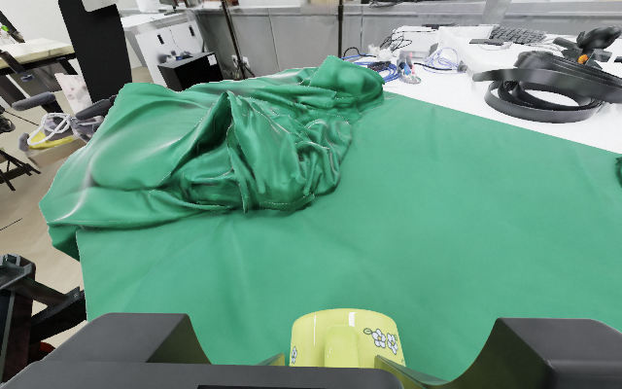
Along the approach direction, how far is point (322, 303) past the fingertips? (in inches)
4.0 in.
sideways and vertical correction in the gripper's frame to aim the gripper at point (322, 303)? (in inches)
0.1 in left / 1.8 in down.
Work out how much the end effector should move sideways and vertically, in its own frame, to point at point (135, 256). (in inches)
10.0 in left / 1.1 in down.
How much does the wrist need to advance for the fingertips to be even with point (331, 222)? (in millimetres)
193 mm.
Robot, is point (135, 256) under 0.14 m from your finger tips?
No.
